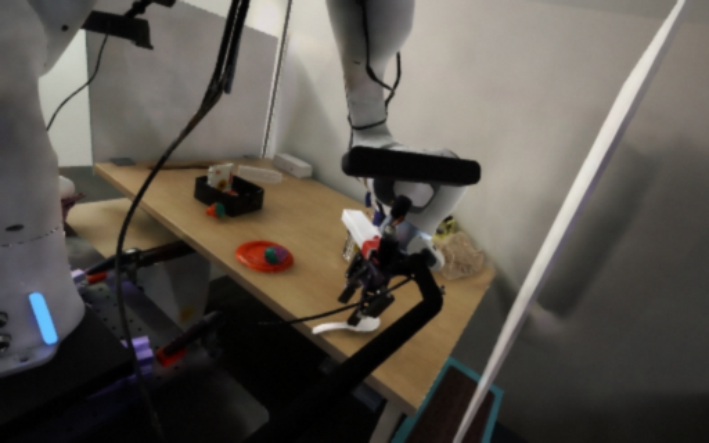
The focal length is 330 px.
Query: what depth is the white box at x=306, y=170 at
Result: 148.6 cm.
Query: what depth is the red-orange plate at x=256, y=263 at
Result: 77.2 cm.
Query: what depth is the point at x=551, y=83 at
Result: 99.1 cm.
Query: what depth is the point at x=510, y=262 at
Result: 115.2 cm.
